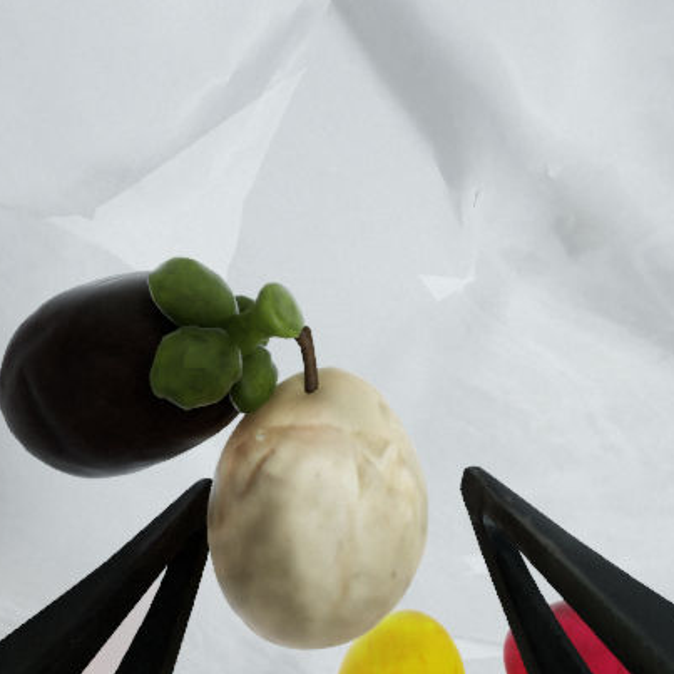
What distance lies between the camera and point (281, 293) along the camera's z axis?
0.203 feet

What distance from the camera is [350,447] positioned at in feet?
0.197

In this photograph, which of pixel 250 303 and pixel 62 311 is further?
pixel 250 303

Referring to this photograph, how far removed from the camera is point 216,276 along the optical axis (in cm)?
6.5

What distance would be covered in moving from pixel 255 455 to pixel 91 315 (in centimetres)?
4.7

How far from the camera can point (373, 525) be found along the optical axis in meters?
0.057

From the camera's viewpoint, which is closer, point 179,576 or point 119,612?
point 119,612

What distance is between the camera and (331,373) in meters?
0.073

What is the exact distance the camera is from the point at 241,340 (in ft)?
0.205

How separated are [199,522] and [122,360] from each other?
0.195 feet

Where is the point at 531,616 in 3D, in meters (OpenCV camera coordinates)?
(0.050, 0.073, 0.063)

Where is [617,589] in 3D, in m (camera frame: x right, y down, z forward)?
(0.051, 0.047, 0.045)

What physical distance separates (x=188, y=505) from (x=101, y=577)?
0.073 ft

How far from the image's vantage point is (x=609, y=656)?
0.095 m

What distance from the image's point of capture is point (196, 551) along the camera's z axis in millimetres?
75

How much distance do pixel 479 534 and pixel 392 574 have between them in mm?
38
